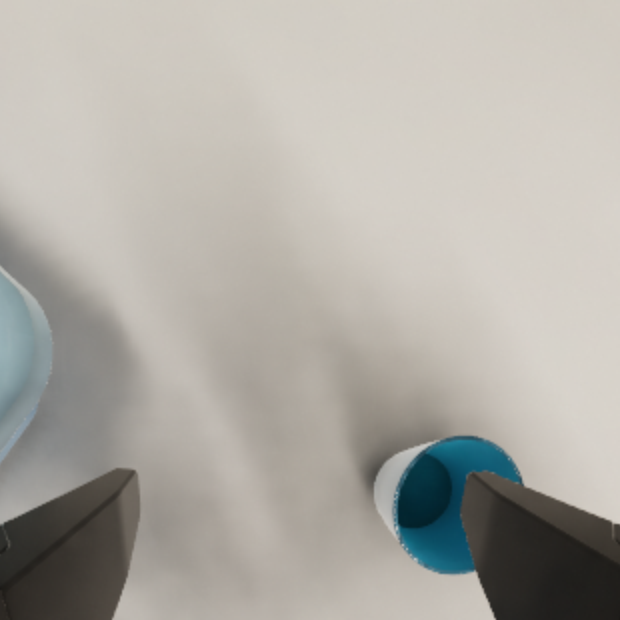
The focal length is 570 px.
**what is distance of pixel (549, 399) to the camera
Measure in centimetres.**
21.8

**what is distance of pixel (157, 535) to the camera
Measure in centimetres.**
19.3

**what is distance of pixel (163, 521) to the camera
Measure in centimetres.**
19.5

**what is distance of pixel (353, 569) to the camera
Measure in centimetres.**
19.7

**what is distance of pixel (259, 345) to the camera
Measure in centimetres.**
21.2

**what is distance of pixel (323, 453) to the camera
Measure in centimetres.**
20.6

